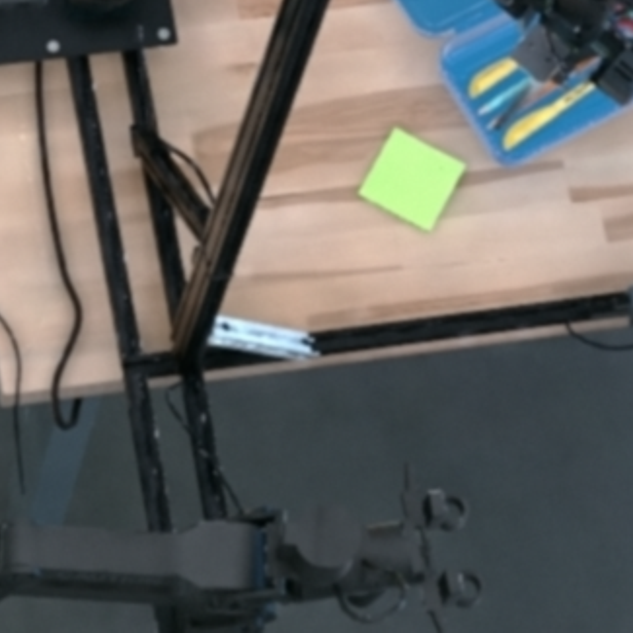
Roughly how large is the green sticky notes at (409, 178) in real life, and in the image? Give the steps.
Physical size ~ 7.4 cm
Edges: (376, 161), (446, 198)
Size in pixels = sqrt((446 - 376)**2 + (198 - 161)**2) = 79 px
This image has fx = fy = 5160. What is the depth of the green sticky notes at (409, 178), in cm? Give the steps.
Distance = focal length * physical size / size in pixels = 5160 * 7.4 / 79 = 483.3 cm
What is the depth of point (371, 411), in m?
5.627
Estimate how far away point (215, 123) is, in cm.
482.8
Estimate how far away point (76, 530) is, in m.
4.436
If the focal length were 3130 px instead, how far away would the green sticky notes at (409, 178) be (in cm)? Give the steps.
Distance = focal length * physical size / size in pixels = 3130 * 7.4 / 79 = 293.2 cm
